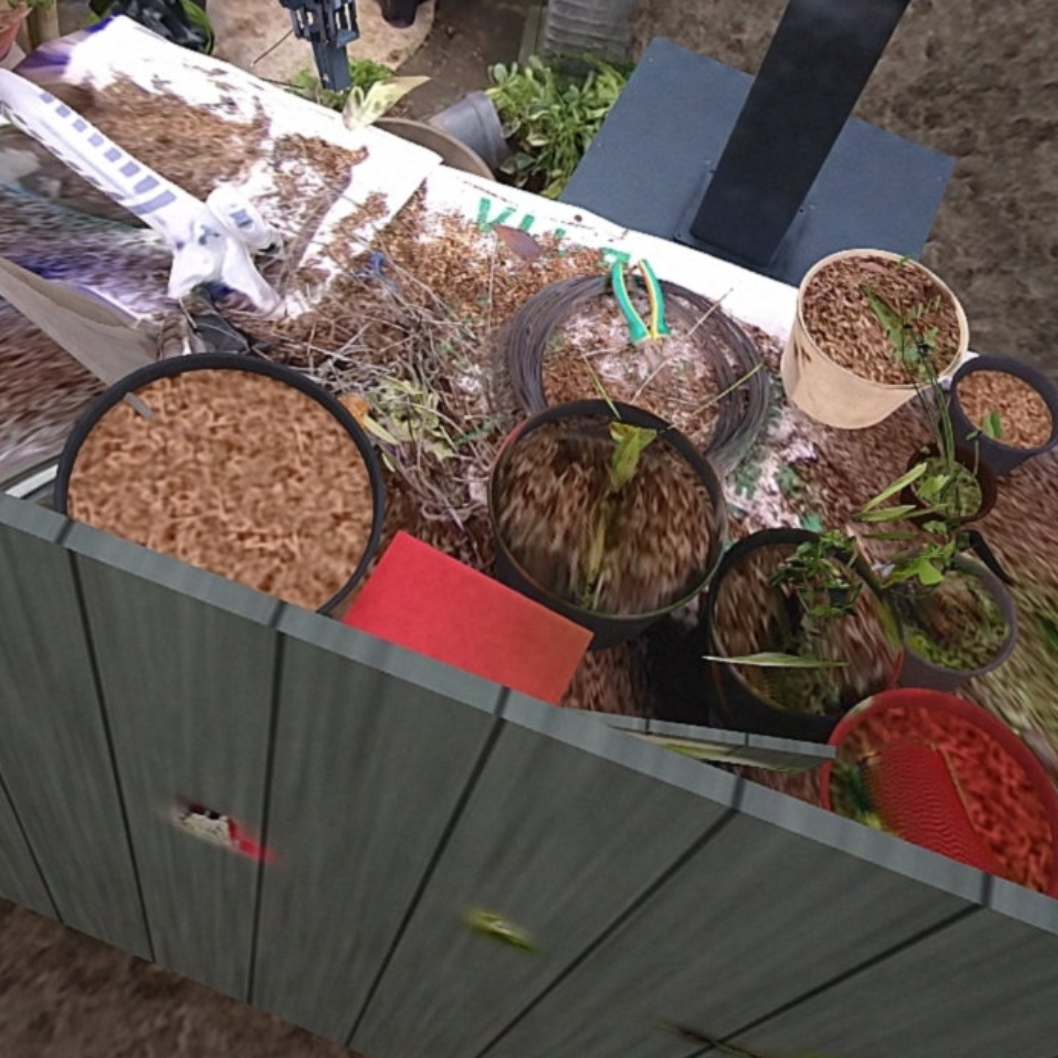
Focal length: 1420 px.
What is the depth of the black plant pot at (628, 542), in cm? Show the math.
True span ≈ 24.3 cm
Edge pixels: (505, 438), (698, 593)
Span in the image = √((698 − 505)² + (593 − 438)²) = 248 px
Distance = focal length × true span / span in the image = 1420 × 24.3 / 248 = 139.1 cm
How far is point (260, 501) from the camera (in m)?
1.309
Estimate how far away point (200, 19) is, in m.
2.756
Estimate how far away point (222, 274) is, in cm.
166.4
